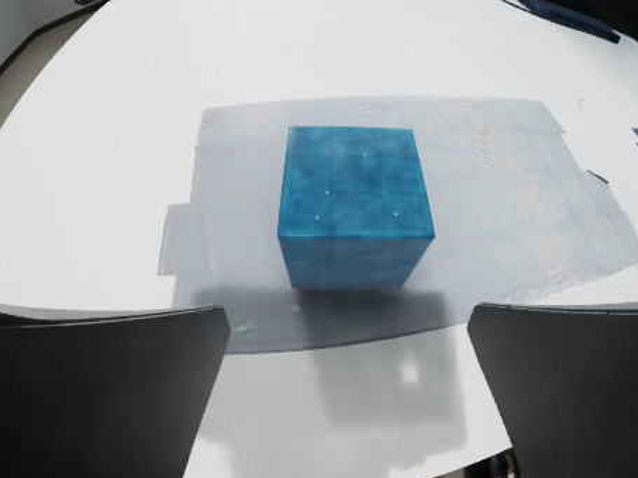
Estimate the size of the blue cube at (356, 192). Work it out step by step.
Actual size ≈ 7.9 cm
Opposite edges: (356, 126), (356, 289)
Size in pixels = 289 - 126 = 163 px
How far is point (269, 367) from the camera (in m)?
0.135
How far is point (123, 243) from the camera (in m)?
0.167
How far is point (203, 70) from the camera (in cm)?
27.1
